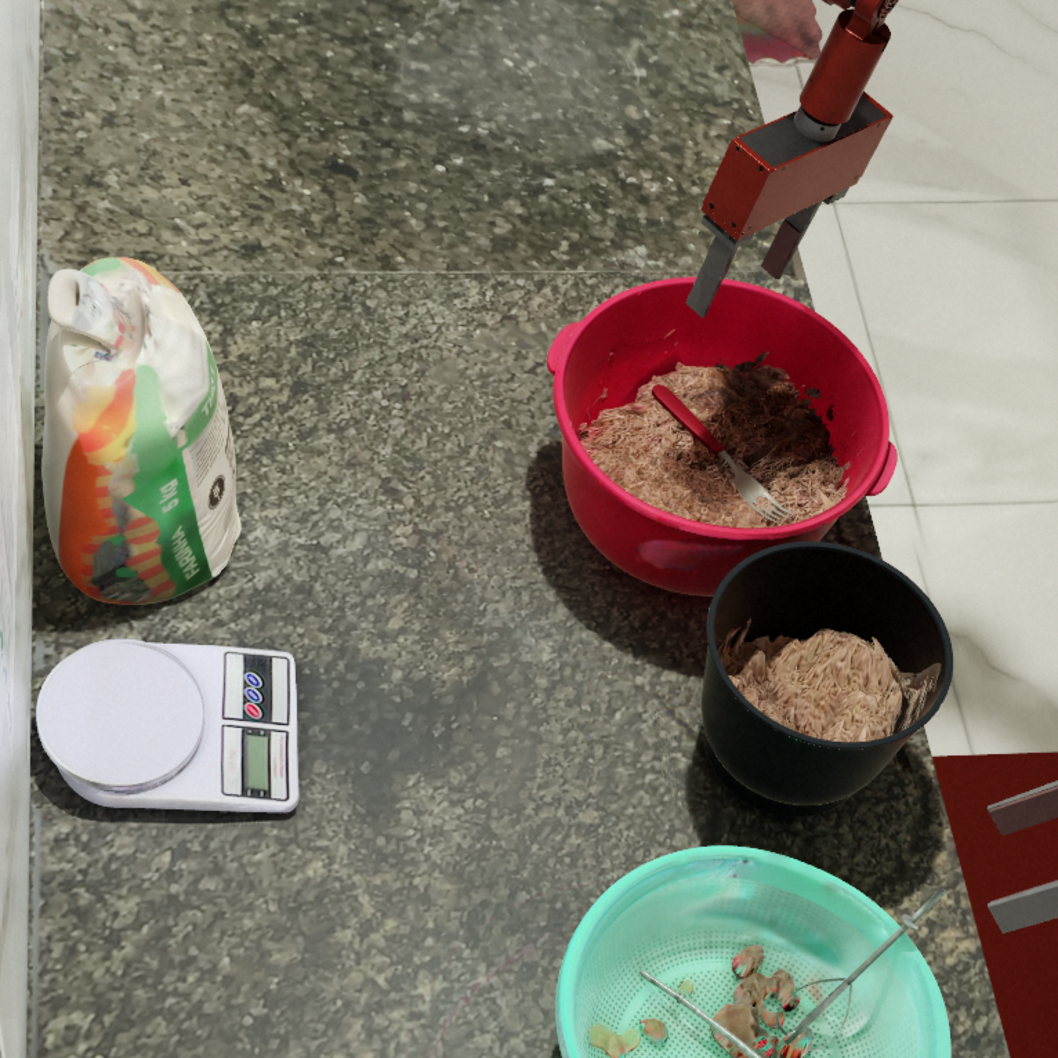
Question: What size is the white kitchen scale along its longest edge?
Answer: roughly 0.22 m

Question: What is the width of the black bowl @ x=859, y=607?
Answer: roughly 0.23 m

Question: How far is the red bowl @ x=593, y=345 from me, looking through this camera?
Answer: roughly 1.99 m

